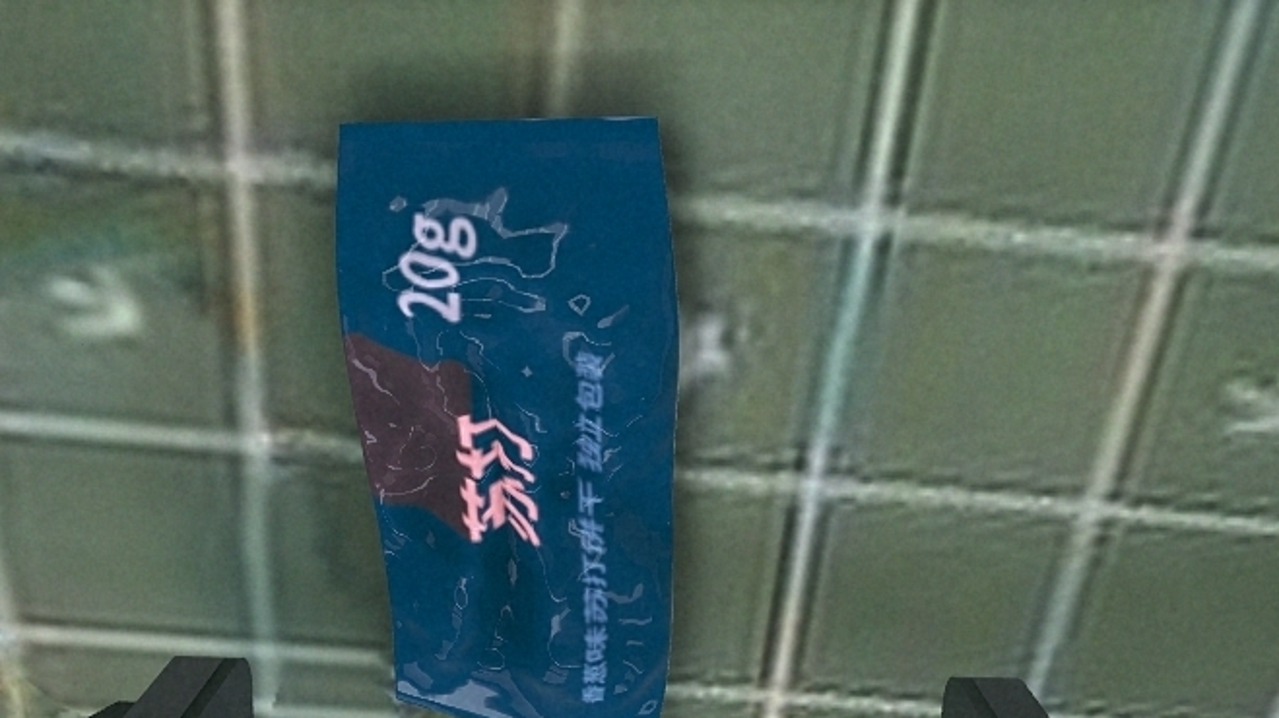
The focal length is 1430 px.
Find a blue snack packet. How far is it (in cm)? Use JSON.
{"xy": [571, 255], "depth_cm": 21.8}
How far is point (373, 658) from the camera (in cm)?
27.7
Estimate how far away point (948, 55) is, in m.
0.215
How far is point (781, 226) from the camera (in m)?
0.229
